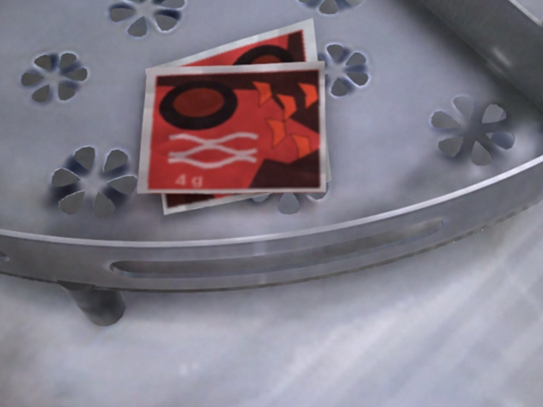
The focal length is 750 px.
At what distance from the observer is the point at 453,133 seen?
0.250m

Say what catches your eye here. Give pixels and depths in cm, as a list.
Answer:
- red packet [215, 154]: 23.7 cm

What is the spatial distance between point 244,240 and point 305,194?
0.153 feet

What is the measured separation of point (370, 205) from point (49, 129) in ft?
0.364

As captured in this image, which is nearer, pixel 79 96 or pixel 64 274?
pixel 64 274

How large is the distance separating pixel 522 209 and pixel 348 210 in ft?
0.180

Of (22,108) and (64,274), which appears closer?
(64,274)

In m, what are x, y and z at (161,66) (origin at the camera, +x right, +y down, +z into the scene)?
(-0.038, -0.048, 0.262)

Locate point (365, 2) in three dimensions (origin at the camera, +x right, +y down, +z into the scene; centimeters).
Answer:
(3.5, -7.5, 27.8)

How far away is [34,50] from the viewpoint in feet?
0.890

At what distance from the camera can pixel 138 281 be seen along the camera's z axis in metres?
0.222

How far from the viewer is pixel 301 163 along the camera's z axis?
23.6 centimetres

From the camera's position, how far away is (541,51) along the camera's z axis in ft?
0.778

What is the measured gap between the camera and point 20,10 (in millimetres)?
280

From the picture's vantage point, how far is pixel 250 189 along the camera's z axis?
232 millimetres

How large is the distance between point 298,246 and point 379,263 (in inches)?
1.39

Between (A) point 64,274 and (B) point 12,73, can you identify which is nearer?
(A) point 64,274

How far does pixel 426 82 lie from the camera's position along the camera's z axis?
0.260 m
